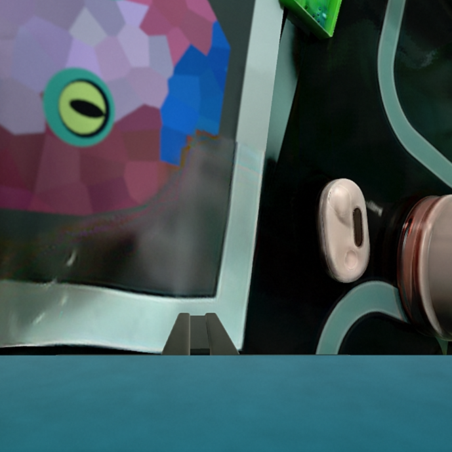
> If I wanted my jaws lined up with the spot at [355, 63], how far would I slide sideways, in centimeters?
Right 11.6 cm.
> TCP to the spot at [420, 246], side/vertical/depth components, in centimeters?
Right 16.7 cm, up 2.6 cm and forward 16.0 cm.
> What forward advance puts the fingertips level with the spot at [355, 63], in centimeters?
About 14.6 cm.
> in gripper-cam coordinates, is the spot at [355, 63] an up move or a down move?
Up.
